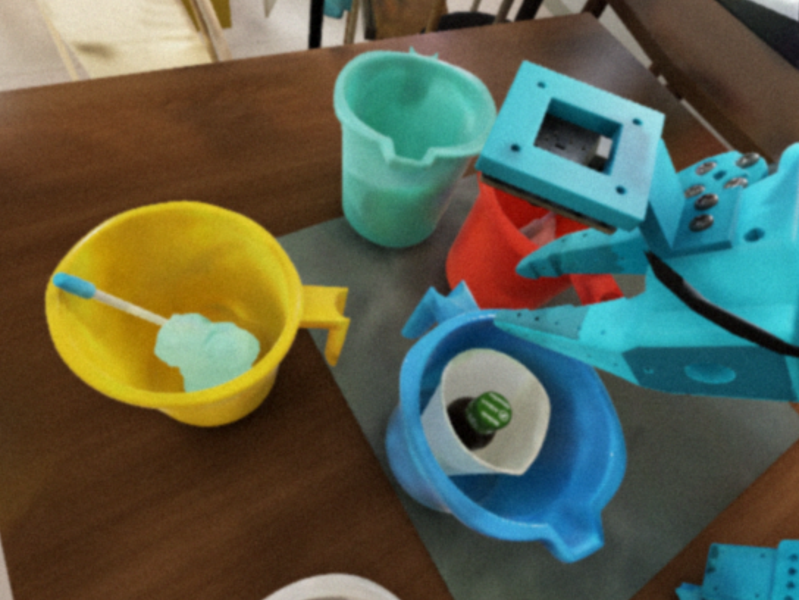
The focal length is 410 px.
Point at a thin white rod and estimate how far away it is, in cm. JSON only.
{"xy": [82, 290], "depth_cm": 20.5}
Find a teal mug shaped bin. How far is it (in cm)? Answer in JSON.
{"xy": [407, 119], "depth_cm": 37.8}
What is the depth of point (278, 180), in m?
0.41
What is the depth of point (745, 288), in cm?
10.4
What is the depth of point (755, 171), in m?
0.12
